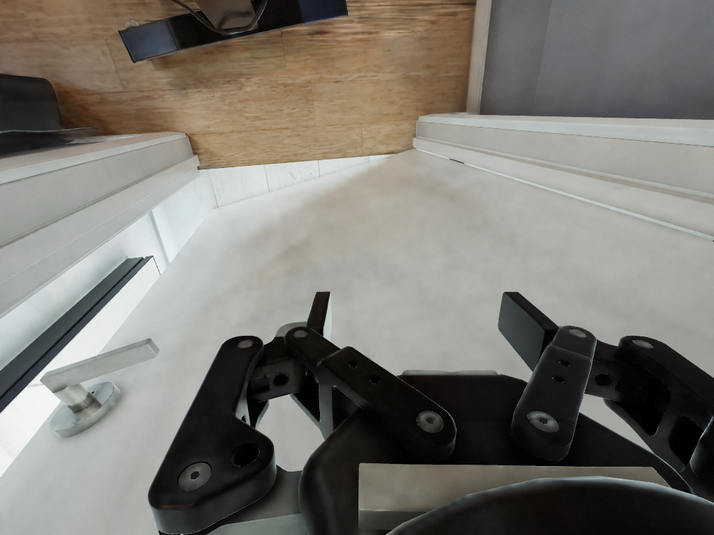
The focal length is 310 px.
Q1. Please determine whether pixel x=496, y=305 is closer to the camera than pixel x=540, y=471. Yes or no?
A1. No

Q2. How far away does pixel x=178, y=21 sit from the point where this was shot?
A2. 84.3 cm

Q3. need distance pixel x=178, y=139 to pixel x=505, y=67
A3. 104.3 cm

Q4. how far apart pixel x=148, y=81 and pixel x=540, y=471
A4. 132.7 cm

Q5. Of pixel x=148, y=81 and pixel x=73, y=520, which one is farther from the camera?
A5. Pixel x=148, y=81

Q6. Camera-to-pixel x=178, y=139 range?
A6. 99.1 cm

